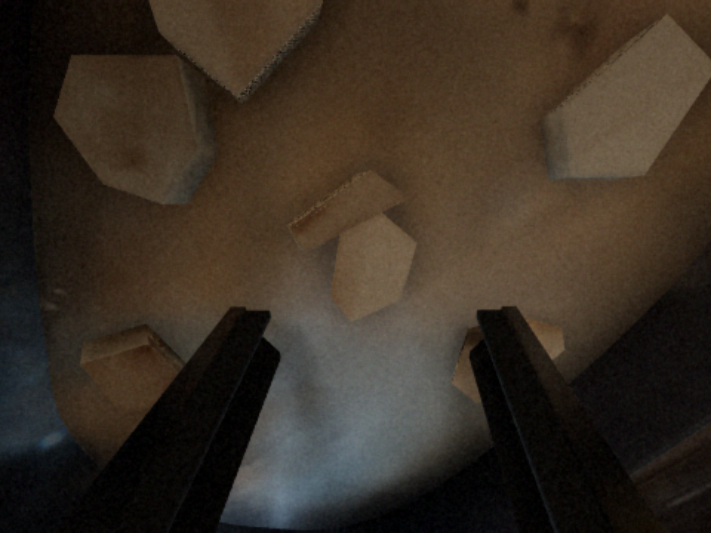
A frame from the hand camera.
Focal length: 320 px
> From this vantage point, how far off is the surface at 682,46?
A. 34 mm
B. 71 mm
B
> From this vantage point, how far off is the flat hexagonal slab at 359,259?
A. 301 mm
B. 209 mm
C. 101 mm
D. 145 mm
C
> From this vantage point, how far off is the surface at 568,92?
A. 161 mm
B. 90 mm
B
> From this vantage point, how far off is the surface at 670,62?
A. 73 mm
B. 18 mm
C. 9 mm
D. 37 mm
A
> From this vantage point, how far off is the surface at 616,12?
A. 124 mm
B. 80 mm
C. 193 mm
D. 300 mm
B
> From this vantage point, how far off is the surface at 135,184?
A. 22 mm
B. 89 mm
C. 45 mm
B
